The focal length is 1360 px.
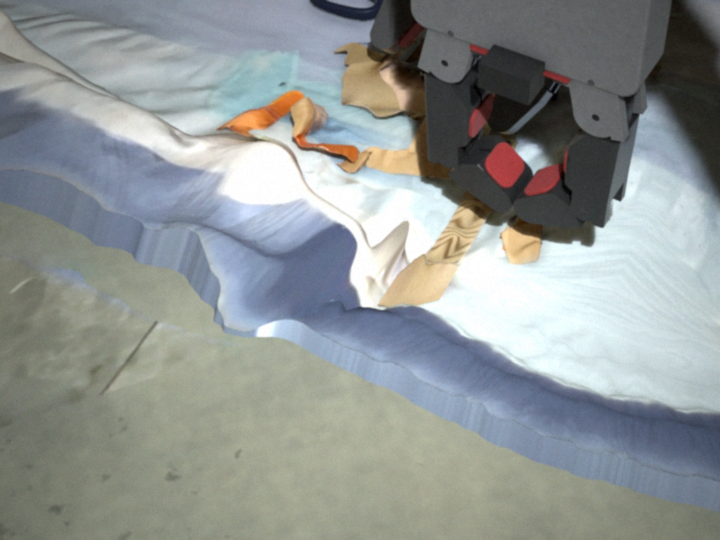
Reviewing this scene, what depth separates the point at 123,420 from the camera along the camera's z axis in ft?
3.465

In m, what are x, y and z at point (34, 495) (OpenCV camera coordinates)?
(-0.244, 0.169, 1.020)

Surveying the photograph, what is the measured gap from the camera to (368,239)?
1148 millimetres

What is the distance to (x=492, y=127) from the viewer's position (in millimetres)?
1172

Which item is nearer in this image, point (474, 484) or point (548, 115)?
point (474, 484)

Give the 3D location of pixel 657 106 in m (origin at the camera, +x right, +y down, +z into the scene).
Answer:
(0.265, -0.146, 1.206)

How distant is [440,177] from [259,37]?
25.8 cm

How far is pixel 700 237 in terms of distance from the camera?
1.123 m

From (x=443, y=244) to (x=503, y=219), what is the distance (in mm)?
60

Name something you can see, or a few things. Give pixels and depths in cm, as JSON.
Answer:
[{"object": "curled orange-tan card strip", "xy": [307, 115], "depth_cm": 118.4}, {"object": "wavy-patterned card strip", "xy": [422, 287], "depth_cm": 110.4}, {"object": "folded tan card scrap", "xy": [518, 232], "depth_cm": 112.9}]

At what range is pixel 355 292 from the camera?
1101 millimetres

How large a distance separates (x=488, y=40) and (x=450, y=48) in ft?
0.126

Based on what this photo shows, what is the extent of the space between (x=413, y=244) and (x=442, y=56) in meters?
0.199

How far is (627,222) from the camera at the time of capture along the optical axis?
1.135 m

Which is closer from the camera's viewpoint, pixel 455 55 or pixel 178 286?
pixel 455 55

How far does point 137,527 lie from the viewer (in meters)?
0.997

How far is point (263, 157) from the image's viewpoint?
3.827 ft

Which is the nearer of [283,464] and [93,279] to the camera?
[283,464]
